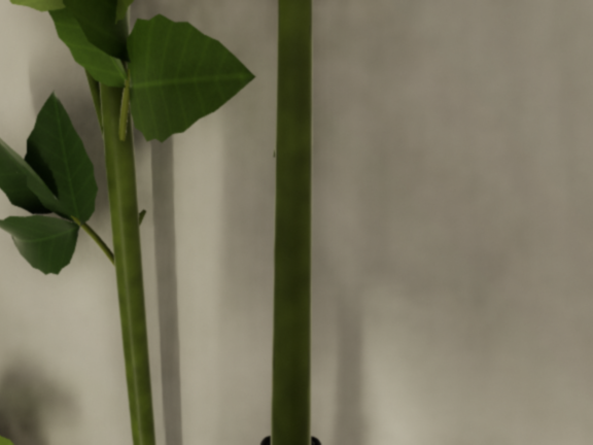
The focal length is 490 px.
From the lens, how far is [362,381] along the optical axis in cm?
13.5

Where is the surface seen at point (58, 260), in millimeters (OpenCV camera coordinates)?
(-64, 10, 127)

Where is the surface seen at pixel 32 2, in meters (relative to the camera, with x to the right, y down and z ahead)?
(-0.054, -0.045, 0.097)

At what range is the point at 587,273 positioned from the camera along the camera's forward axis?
0.390 feet

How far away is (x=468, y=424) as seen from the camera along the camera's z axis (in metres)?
0.130

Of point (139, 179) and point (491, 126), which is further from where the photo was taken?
point (139, 179)

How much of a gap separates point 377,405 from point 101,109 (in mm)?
105

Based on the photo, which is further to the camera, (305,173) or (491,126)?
(491,126)

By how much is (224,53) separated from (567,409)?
0.382 feet

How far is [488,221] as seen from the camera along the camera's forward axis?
12.2cm

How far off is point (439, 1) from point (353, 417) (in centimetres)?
10.9

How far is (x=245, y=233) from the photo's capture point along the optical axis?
136 mm

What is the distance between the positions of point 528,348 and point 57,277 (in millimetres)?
137

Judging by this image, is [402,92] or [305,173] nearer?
[305,173]

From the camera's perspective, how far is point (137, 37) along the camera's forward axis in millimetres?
92

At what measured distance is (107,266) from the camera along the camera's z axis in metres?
0.147

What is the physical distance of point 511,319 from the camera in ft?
0.407
